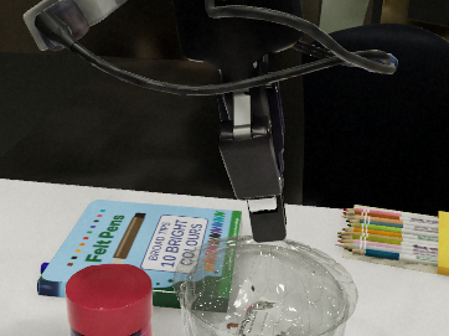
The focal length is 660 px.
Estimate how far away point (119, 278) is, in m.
0.384
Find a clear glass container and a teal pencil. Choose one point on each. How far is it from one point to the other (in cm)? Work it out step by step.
Clear glass container: pixel (266, 305), depth ≈ 41.4 cm
Teal pencil: pixel (402, 258), depth ≈ 62.8 cm
Gap across the image ≈ 15.6 cm
Depth gap = 62.8 - 41.4 = 21.4 cm
Straight-line distance = √(gap across the image² + depth gap²) = √(15.6² + 21.4²) = 26.5 cm
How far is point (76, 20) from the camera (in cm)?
31.5
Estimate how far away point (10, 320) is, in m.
0.548
